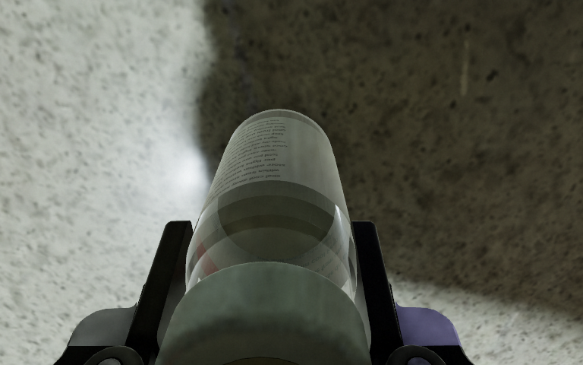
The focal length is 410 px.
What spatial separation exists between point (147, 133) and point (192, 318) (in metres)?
0.14

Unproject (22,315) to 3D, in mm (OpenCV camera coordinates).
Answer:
(-154, 76, 237)

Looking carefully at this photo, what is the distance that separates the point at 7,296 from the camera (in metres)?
0.23

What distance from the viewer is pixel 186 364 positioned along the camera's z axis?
0.229 ft

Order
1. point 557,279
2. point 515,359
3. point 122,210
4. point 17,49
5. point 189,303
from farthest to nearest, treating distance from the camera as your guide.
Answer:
1. point 515,359
2. point 557,279
3. point 122,210
4. point 17,49
5. point 189,303

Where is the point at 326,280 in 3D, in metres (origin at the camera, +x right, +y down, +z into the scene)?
(0.007, 0.019, 0.079)

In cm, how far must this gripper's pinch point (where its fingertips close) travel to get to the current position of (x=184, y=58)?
9.8

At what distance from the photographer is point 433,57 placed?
177 mm

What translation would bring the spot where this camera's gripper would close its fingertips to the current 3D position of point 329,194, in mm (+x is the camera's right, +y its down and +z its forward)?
(15, -14, -10)

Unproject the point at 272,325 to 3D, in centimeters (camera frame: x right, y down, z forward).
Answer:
(-0.3, 2.3, 6.6)

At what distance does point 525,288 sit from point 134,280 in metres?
0.22

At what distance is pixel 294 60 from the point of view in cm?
17.7

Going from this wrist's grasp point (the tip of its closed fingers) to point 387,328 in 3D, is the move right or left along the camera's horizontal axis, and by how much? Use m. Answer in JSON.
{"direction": "right", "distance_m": 0.025}

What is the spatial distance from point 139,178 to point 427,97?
140 mm

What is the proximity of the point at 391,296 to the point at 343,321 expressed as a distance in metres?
0.02

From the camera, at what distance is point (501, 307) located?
240 millimetres

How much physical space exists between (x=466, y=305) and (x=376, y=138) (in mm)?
119

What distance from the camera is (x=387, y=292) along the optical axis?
0.09 metres

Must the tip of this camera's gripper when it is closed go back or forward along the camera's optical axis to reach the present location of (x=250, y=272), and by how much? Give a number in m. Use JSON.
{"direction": "back", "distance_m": 0.045}

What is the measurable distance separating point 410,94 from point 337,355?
141mm

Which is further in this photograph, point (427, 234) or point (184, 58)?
point (427, 234)

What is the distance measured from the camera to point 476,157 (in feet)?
0.65

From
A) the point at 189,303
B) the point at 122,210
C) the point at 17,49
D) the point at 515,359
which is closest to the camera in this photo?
the point at 189,303

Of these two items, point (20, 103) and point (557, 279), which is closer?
point (20, 103)

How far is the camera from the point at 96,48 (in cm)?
17.3

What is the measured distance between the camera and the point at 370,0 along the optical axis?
167 mm
